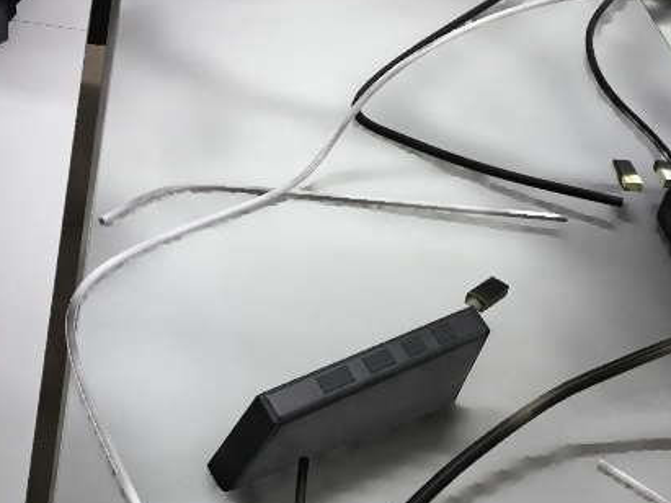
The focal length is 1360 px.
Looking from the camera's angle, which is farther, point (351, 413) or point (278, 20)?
point (278, 20)

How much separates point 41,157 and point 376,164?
160 mm

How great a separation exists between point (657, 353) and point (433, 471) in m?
0.096

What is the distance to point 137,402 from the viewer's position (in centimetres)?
48.8

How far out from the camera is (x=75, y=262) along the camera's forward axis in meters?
1.733

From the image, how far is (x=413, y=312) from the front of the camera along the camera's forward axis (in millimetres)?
567

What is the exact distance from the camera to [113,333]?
0.516m

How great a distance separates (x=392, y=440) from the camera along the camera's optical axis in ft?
1.640

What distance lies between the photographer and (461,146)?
2.264ft

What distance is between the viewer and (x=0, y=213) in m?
0.564

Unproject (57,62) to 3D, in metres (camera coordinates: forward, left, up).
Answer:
(0.675, 0.138, 0.094)

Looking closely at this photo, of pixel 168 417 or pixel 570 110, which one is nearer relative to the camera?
pixel 168 417

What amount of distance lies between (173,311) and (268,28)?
0.265 m

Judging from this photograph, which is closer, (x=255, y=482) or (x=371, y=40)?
(x=255, y=482)

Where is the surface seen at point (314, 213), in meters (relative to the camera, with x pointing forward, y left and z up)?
(0.612, 0.010, 0.017)

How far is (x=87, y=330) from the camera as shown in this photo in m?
0.515

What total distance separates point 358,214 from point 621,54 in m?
0.279
